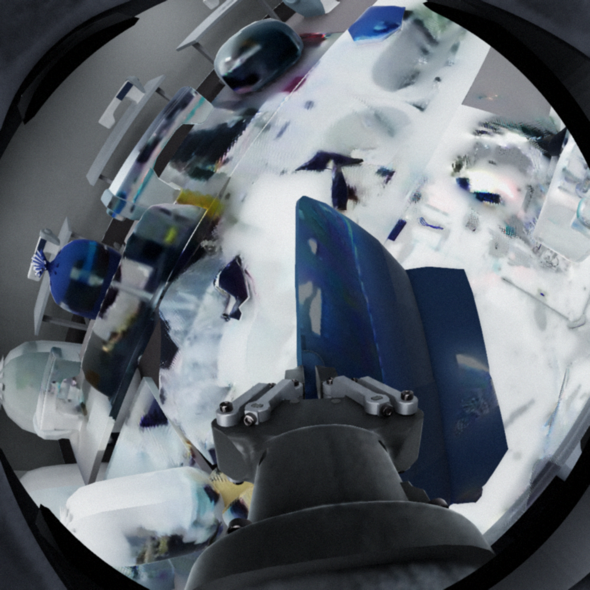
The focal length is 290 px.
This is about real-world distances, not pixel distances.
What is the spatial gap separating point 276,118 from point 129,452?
1327 millimetres

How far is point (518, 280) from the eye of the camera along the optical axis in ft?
1.24

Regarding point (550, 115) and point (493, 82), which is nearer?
point (550, 115)

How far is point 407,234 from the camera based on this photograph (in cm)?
50.0

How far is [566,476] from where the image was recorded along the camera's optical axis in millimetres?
507

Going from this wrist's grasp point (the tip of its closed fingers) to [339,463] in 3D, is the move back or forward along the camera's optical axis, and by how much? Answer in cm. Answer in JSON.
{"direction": "back", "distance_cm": 16.5}

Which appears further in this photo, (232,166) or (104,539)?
(232,166)

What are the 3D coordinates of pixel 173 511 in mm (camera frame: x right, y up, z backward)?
(-250, -447, -452)

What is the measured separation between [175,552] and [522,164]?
1061 mm

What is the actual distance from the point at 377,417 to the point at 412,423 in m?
0.01

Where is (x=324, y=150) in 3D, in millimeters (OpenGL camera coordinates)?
(71, 350, -651)

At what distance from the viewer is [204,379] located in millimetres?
732

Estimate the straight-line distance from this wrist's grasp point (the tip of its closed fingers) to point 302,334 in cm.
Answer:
2.7

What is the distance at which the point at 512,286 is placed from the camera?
1.253 feet

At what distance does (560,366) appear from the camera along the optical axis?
12.20 inches

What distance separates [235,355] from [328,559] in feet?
2.31

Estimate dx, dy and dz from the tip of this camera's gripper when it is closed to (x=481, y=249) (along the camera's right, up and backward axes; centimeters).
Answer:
(30.4, 13.5, -19.1)

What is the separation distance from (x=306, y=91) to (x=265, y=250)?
1.815 ft

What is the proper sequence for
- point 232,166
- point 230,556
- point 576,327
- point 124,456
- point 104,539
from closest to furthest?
point 230,556
point 576,327
point 104,539
point 232,166
point 124,456

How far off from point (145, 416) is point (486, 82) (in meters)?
1.44

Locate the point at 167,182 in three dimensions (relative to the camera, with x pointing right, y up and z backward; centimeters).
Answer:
(-51.1, 45.3, -104.6)

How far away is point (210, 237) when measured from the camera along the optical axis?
83.9cm

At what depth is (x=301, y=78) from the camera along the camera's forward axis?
0.79m

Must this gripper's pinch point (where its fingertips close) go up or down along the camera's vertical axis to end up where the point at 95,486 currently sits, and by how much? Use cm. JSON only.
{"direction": "down", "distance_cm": 36.0}

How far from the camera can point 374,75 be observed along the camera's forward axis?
25.58 inches

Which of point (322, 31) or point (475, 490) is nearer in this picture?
point (475, 490)

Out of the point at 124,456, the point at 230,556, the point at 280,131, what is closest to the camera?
the point at 230,556
